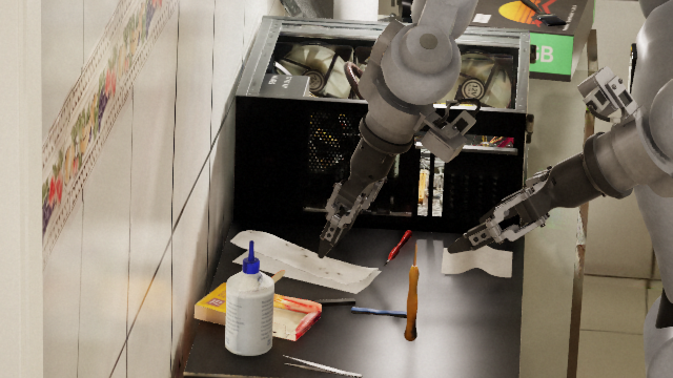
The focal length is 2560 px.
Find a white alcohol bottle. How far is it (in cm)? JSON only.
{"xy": [250, 332], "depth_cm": 322.4}
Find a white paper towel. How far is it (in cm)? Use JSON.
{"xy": [298, 265], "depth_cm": 345.8}
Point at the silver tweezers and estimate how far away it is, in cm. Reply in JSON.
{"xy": [322, 368], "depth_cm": 320.2}
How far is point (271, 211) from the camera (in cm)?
364.5
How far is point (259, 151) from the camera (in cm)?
361.4
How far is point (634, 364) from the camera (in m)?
5.048
